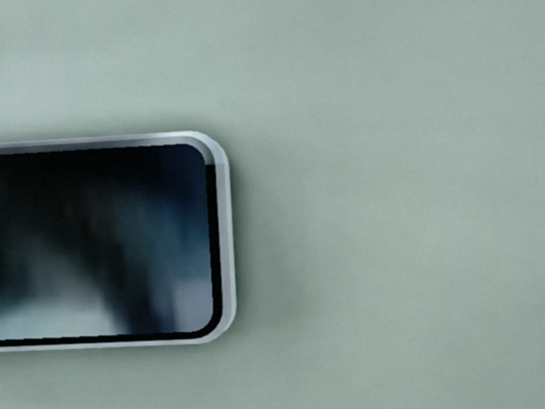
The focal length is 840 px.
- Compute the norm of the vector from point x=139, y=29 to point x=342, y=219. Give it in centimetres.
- 6.8 centimetres
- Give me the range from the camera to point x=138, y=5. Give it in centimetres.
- 20.8 centimetres
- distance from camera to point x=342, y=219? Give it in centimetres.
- 20.2 centimetres
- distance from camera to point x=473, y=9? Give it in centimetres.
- 20.1 centimetres
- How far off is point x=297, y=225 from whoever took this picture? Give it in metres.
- 0.203 metres
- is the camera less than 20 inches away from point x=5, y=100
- yes
